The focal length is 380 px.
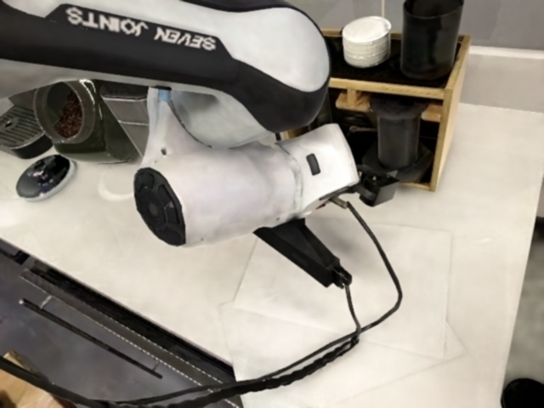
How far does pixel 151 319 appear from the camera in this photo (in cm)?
58.7

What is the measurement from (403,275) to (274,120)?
356mm

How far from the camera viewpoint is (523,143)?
0.63 meters

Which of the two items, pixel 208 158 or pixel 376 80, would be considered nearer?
pixel 208 158

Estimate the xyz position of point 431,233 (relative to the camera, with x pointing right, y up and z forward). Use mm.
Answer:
(236, -43, 566)

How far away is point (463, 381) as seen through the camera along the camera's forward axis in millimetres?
446

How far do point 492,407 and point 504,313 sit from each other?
0.377ft

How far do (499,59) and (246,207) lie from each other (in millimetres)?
543

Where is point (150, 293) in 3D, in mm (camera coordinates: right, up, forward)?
(-195, -144, 614)

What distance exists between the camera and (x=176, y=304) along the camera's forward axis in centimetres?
59.2

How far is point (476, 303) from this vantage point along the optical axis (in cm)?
49.5

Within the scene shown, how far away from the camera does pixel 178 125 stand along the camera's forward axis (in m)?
0.32

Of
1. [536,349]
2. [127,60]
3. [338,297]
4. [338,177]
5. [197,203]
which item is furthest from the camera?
[536,349]

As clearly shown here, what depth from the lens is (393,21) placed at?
2.222 feet

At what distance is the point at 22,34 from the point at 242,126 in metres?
0.15

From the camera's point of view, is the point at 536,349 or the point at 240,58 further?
the point at 536,349

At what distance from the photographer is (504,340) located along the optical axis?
462 millimetres
